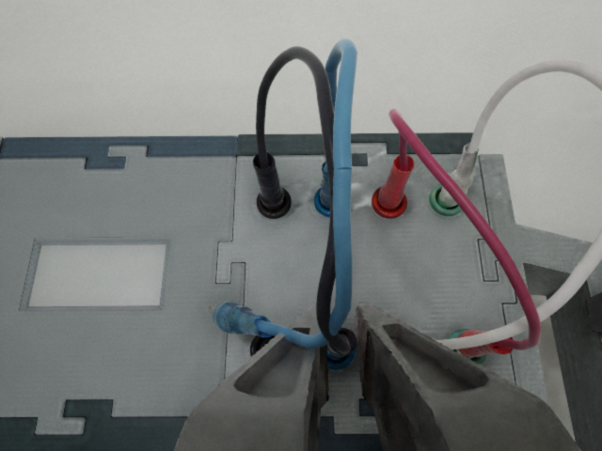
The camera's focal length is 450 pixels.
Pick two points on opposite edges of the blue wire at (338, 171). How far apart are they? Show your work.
True size ≈ 5.6 cm
Edge pixels: (335, 335), (341, 39)
Size in the image = sqrt((341 - 335)^2 + (335 - 39)^2) = 296 px
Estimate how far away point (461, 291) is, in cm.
16.6
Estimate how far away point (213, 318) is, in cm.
13.8
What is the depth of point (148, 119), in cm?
29.8
